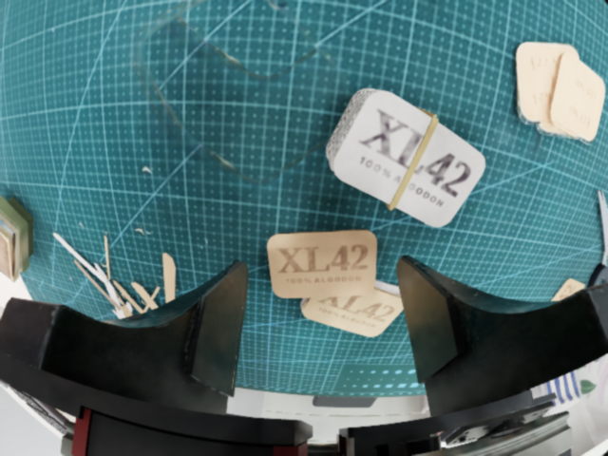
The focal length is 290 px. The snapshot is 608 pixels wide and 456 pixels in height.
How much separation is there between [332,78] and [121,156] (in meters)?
0.116

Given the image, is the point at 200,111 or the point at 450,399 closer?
the point at 450,399

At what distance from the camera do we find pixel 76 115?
0.120 meters

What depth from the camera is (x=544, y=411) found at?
0.298 m

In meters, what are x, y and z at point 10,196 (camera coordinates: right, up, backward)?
(-0.231, 0.025, -0.146)

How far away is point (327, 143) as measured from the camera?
13.0 cm

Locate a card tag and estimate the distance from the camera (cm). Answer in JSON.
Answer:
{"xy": [579, 122], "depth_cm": 10.6}

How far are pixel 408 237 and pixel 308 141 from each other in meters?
0.076

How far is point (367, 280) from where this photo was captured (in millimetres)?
160

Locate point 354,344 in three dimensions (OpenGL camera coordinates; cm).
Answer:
(3.7, -8.6, -20.1)

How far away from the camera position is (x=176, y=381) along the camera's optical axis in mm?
72

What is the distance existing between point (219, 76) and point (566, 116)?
0.597ft

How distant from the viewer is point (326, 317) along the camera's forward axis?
0.589 feet

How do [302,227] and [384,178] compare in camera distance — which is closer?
[384,178]

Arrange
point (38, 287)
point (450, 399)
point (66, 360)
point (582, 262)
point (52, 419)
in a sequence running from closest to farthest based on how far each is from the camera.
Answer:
point (66, 360) → point (450, 399) → point (582, 262) → point (38, 287) → point (52, 419)

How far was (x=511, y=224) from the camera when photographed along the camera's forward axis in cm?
14.7

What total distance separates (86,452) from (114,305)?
0.667 ft

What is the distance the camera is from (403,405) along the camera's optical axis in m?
1.102
